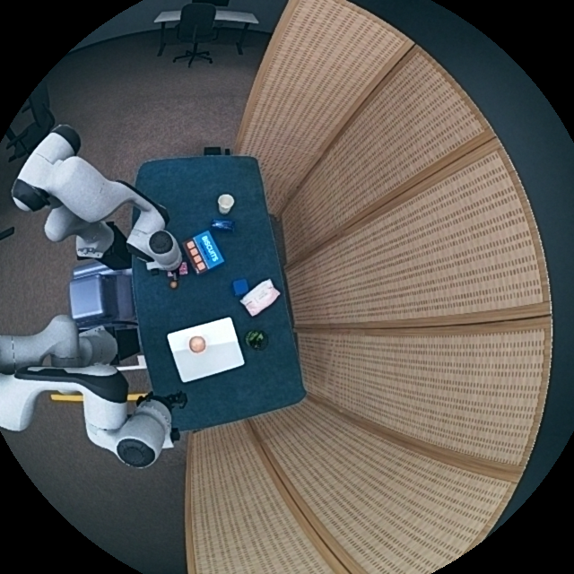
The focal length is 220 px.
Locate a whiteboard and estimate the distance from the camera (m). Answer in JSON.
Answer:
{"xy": [195, 364], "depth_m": 0.873}

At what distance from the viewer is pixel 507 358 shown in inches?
14.71

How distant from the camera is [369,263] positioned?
36.09 inches

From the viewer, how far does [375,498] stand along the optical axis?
0.46 m

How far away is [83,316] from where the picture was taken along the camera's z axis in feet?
2.26

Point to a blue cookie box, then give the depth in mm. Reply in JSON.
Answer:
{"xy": [200, 262], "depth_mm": 903}

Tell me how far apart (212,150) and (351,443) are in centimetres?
248.5

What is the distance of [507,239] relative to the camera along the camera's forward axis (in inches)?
14.26

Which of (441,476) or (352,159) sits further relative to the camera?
(352,159)

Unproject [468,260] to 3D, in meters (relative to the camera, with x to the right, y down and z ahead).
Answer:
(0.531, -0.077, 0.491)

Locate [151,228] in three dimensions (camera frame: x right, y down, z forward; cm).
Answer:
(-40.8, -17.6, 56.2)

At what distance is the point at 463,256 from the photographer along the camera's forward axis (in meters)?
0.51

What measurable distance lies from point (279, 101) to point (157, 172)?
713 mm

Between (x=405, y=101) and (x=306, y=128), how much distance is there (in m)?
0.53

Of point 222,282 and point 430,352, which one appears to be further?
point 222,282

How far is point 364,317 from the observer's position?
3.263 ft

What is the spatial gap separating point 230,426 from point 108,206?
152.8 centimetres

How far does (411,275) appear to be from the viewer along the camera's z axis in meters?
0.71

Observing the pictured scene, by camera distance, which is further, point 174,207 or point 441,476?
point 174,207
